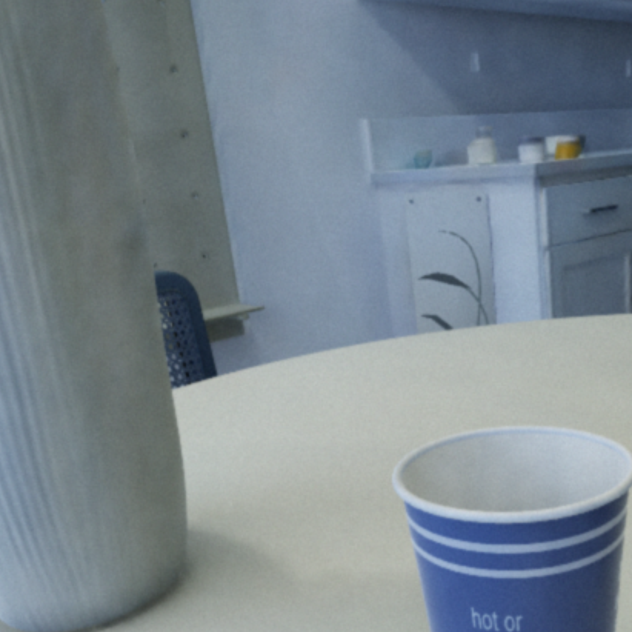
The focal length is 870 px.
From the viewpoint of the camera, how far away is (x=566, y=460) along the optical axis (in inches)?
12.73

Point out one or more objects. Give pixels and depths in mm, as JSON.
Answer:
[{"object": "blue cup", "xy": [511, 529], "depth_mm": 255}]

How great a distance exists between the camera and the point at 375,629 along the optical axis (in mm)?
411

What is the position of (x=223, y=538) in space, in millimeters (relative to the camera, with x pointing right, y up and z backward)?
(-55, -141, -549)

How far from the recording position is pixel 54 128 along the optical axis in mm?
411

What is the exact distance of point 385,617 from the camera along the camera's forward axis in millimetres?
421

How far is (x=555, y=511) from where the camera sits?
0.819 ft

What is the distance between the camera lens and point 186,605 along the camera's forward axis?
467mm

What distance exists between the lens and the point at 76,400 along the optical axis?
1.378 ft

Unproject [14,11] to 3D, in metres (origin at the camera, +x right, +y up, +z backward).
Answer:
(-0.116, 0.118, -0.402)

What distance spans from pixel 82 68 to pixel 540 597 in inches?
12.25

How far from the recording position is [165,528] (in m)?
0.476
